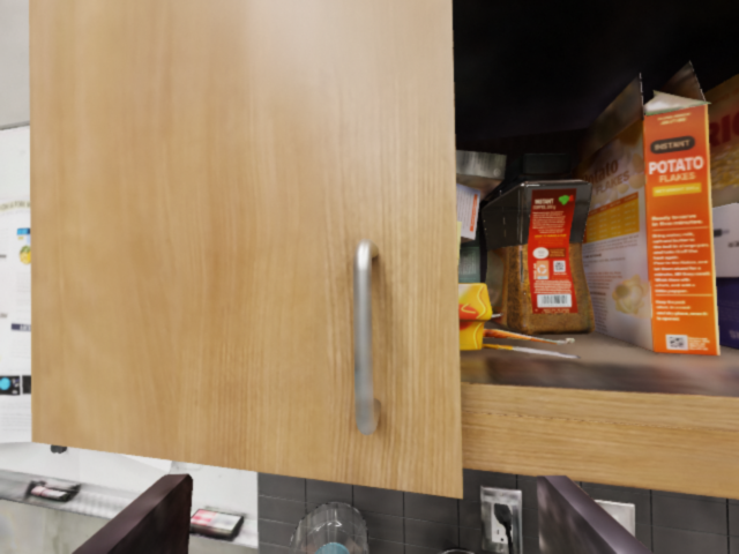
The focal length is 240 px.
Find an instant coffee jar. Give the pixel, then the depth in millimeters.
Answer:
[555,222], 290 millimeters

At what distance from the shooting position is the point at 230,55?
0.167 meters

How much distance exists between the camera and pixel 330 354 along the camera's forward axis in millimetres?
153

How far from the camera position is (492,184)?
1.010 ft

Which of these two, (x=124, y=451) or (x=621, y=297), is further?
(x=621, y=297)

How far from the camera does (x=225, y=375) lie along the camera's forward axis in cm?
16.6

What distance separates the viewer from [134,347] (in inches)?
7.08

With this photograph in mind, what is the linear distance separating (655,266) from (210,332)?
37.9cm

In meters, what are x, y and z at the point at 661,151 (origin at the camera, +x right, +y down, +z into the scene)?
(0.264, -0.113, 0.215)

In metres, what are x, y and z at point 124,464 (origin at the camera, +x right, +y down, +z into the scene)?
(-0.766, 0.586, 0.740)

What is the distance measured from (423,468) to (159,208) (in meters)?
0.253

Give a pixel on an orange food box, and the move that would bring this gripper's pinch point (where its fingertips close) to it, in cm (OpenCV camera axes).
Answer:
(665, 262), offset (26.7, -7.3, 14.2)

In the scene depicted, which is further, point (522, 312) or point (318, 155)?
point (522, 312)

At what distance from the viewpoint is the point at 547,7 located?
0.212 m

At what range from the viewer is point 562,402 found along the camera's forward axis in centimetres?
15.2

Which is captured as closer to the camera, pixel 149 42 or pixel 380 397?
pixel 380 397

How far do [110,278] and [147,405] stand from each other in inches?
3.99

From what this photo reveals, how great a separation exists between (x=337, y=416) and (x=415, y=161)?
167mm

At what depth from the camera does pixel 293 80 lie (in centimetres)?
15.9
